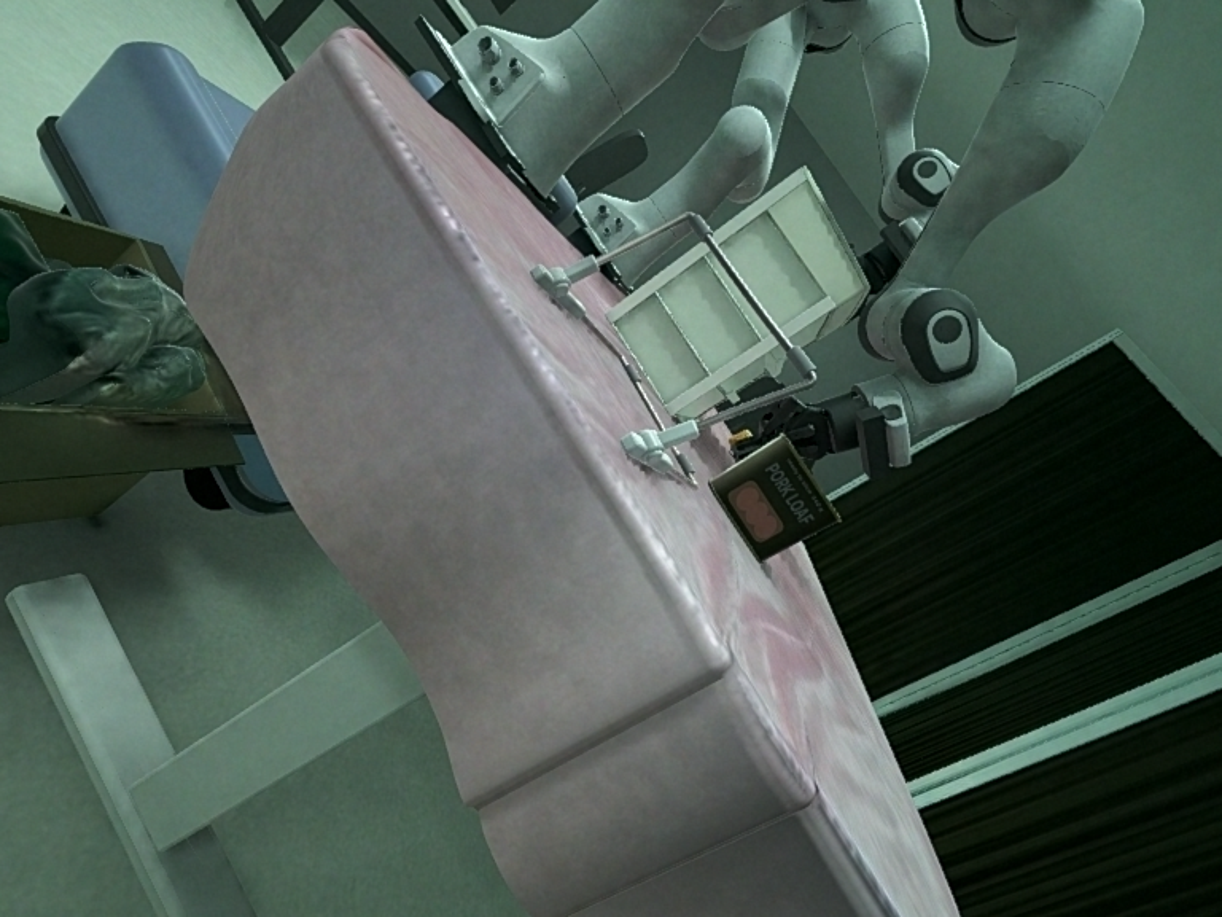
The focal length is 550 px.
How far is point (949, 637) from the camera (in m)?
1.579
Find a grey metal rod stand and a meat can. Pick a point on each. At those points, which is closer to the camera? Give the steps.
Grey metal rod stand: at (651, 446), depth ≈ 32.3 cm
Meat can: at (767, 479), depth ≈ 51.5 cm
Comparison: 32.3 < 51.5
Closer: grey metal rod stand
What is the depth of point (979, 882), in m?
0.823
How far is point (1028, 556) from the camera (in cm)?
153.4
